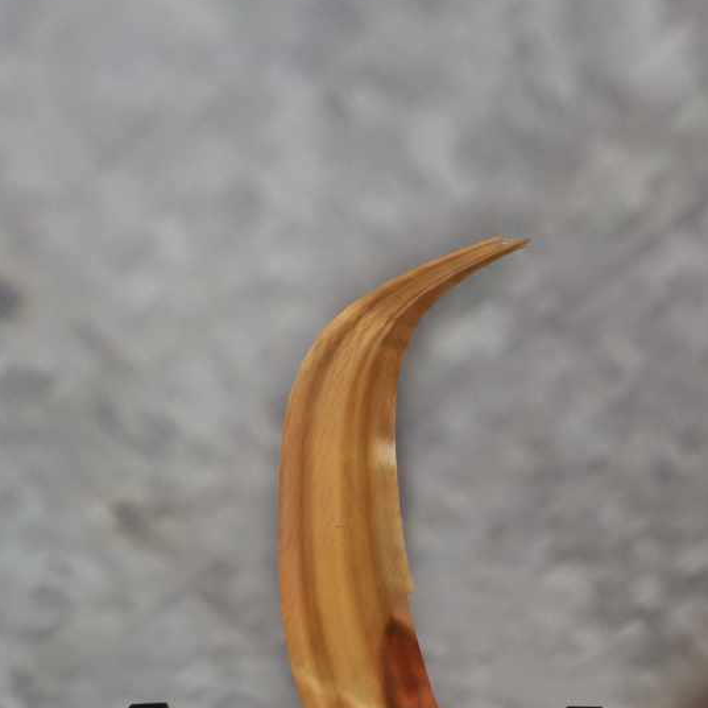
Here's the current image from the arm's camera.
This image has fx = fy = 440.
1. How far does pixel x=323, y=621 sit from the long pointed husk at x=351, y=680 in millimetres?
22 millimeters
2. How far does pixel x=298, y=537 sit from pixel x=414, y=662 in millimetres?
59 millimeters
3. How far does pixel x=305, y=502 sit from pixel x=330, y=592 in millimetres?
27 millimeters
